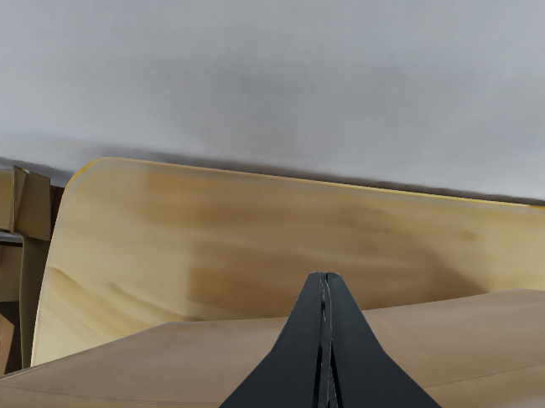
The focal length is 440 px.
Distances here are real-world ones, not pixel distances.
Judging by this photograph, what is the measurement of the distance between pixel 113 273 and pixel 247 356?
12.56 inches

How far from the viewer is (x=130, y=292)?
49.6 cm

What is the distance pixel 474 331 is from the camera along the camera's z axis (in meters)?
0.23

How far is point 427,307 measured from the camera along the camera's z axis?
374mm

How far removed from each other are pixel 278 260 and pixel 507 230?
0.27m

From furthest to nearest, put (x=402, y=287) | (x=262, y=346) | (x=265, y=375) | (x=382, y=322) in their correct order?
(x=402, y=287) → (x=382, y=322) → (x=262, y=346) → (x=265, y=375)

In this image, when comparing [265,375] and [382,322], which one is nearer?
[265,375]

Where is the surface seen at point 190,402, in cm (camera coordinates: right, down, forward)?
(-3.0, 7.2, 14.8)

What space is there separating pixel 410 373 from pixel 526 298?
217 mm

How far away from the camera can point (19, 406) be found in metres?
0.13

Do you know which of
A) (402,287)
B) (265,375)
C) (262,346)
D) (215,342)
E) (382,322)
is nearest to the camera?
(265,375)

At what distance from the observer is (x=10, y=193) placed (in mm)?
812

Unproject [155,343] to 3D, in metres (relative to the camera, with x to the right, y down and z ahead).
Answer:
(-0.080, 0.096, 0.287)

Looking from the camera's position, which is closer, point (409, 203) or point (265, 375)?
point (265, 375)

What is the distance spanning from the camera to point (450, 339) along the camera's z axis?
216mm

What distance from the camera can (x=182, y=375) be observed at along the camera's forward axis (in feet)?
0.63

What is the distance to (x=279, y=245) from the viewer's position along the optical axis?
0.49m

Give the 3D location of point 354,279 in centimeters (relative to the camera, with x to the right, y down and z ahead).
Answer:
(8.8, 8.4, 47.6)

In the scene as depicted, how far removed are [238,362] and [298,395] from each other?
0.18 meters

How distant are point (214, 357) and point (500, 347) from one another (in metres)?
0.15

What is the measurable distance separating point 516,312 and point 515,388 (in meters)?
0.17

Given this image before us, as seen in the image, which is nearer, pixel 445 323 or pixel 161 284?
pixel 445 323

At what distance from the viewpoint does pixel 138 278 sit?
49.7 cm
